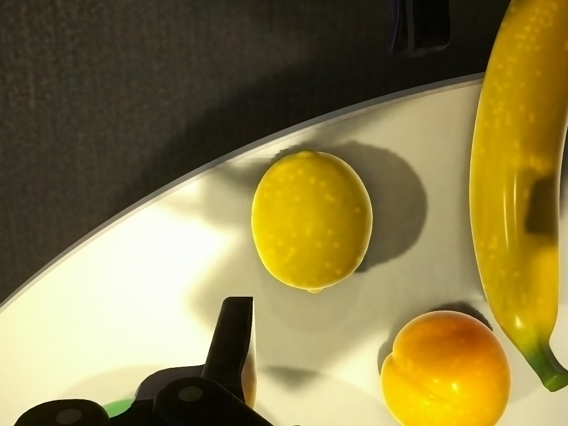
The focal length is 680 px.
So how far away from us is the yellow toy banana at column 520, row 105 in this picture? Approx. 27.5 cm.
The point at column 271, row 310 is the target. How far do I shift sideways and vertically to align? Left 4.7 cm and down 8.1 cm.
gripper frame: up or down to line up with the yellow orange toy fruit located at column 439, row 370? Down.
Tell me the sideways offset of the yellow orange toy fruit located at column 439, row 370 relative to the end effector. Right 2.9 cm.
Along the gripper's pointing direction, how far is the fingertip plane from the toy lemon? Approx. 10.7 cm.
